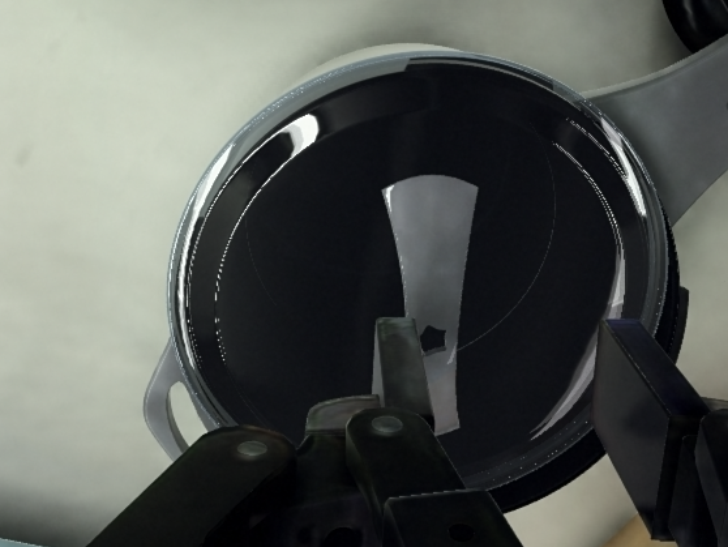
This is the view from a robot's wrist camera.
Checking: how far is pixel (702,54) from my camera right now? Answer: 20.4 centimetres
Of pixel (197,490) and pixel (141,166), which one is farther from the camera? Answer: pixel (141,166)
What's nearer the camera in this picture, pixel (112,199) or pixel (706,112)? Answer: pixel (706,112)
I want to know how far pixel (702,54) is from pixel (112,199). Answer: 17.2 centimetres
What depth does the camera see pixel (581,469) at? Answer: 22.9 centimetres
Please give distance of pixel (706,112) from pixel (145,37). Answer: 15.5 centimetres
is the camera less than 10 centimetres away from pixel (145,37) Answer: no
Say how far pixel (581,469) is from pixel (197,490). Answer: 14.1 centimetres
